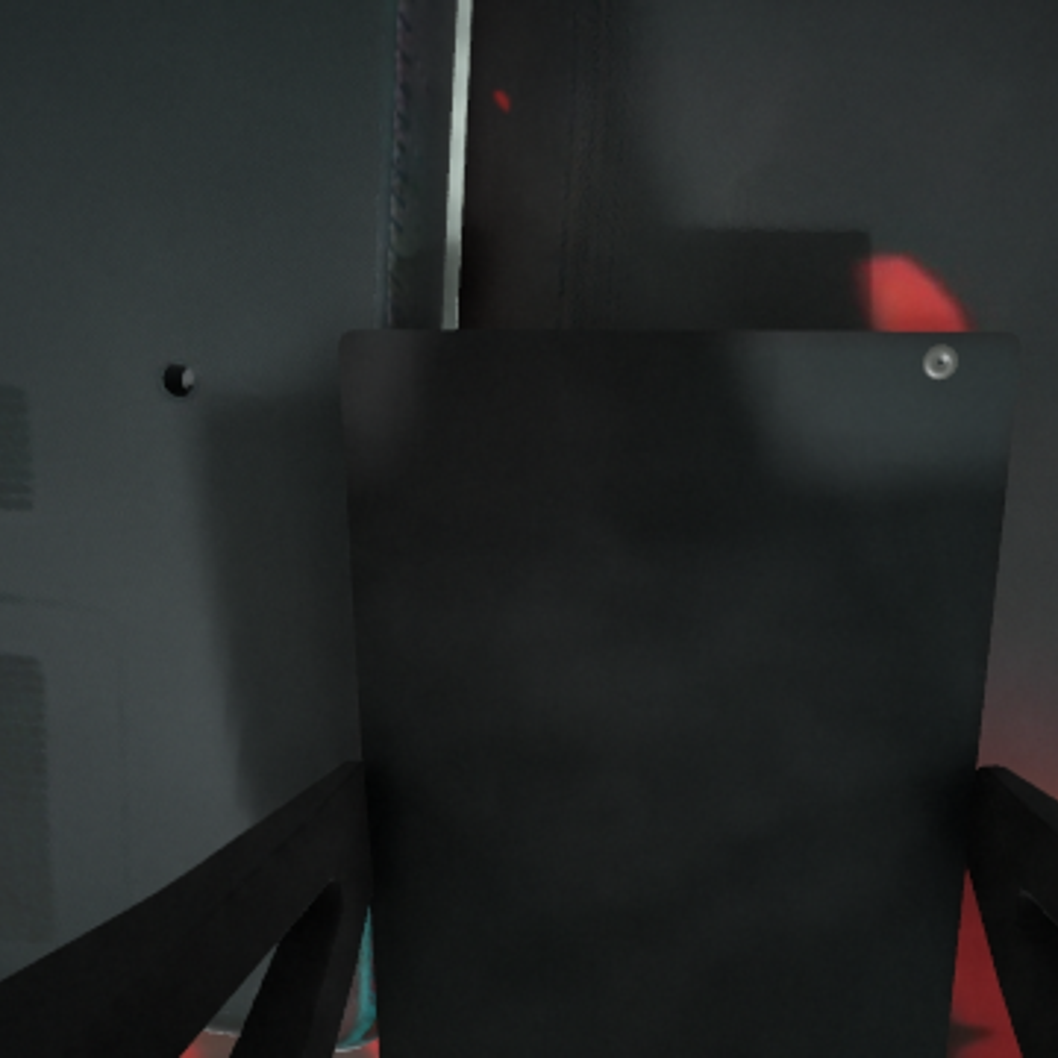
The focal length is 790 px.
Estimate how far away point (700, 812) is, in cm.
10.3
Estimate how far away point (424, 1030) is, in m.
0.110
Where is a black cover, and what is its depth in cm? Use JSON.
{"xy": [674, 859], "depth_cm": 10.4}
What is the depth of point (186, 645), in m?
0.135
